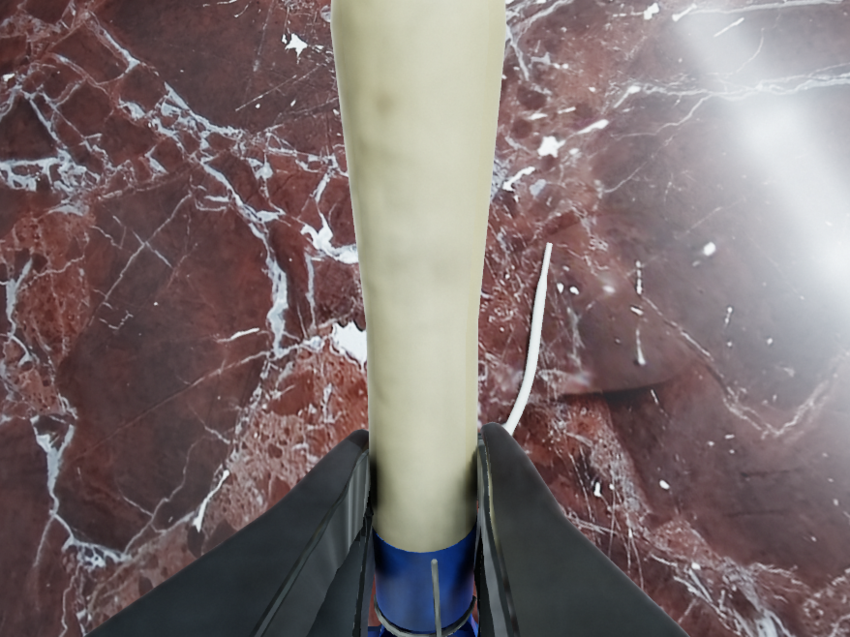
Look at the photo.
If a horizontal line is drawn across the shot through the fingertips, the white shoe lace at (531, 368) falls above it.
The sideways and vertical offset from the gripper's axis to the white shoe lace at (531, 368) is 33 mm to the right and 74 mm down.
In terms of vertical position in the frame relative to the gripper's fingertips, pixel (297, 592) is further down.
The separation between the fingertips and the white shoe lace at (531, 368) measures 163 mm.
